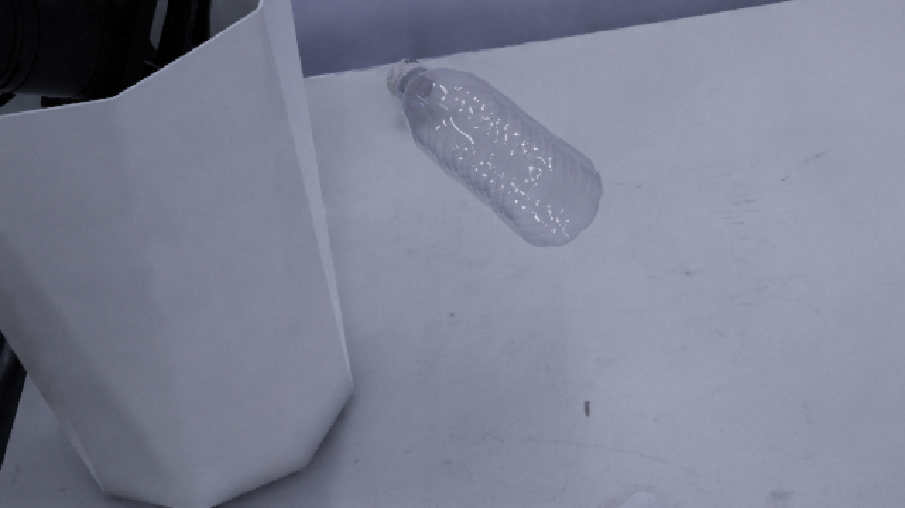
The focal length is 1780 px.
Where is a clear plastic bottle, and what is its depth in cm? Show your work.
Location: (540, 206)
Endpoints: (463, 187), (525, 112)
Span in pixels = √((525 - 463)² + (187 - 112)²) = 97 px
Real span ≈ 6.3 cm
Depth = focal length × real span / span in pixels = 1780 × 6.3 / 97 = 115.6 cm
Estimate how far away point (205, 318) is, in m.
0.900
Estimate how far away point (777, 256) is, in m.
1.084
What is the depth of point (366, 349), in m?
1.075
